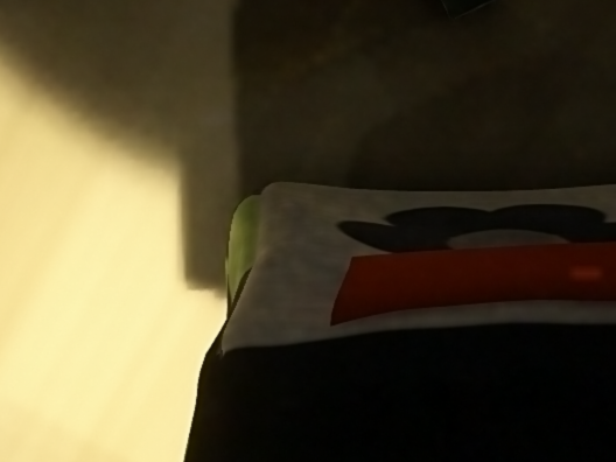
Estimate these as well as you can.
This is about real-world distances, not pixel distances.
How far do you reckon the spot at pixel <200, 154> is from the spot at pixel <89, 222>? 25mm
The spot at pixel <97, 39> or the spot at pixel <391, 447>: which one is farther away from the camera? the spot at pixel <97, 39>
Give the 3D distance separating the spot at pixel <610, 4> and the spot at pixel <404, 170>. 47mm
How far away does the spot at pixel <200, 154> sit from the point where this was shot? 206mm
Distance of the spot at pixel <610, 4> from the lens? 201mm
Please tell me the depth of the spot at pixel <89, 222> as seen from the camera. 208mm
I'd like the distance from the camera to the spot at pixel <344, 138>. 206mm
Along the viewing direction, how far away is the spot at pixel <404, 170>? 207mm
